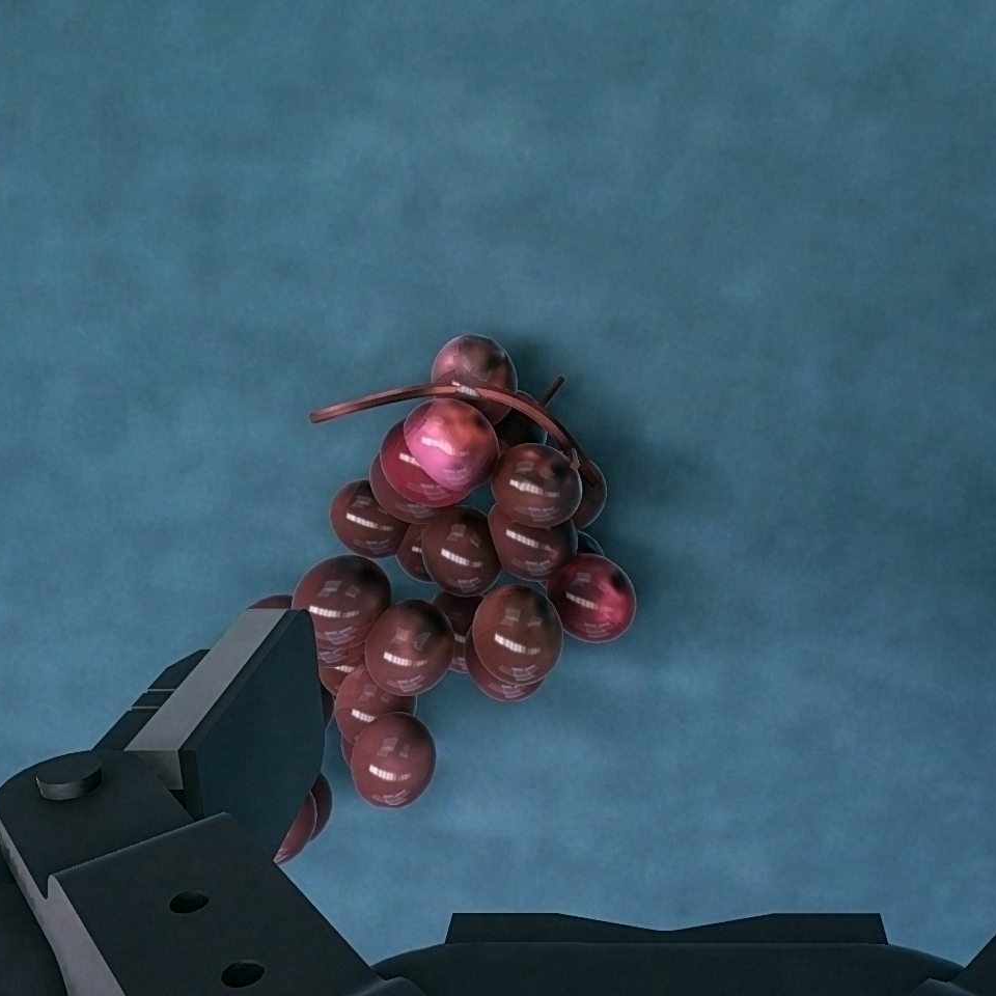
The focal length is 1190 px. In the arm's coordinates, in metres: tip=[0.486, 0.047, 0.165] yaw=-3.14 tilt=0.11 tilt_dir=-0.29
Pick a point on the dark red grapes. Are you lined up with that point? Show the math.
Dark red grapes: pixel (389, 514)
Going straight down, the gripper lands at: (723, 429)
Offset right in the picture ≈ -0.076 m
Offset up in the picture ≈ -0.017 m
Picture right, in the arm's axes = (cos(yaw), sin(yaw)) = (cos(-3.14), sin(-3.14)) = (-1.000, -0.002)
Picture up, in the arm's axes = (-sin(yaw), cos(yaw)) = (0.002, -1.000)
Move = offset right × picture right + offset up × picture up = -0.076 × (-1.000, -0.002) + (-0.017) × (0.002, -1.000) = (0.076, 0.017) m
New position = tip + move = (0.486, 0.047) + (0.076, 0.017) = (0.562, 0.064) m
Length of the move = √(0.076² + 0.017²) = 0.078 m
Lined up (within 0.02 m)? 0.078 ≥ 0.02, so no
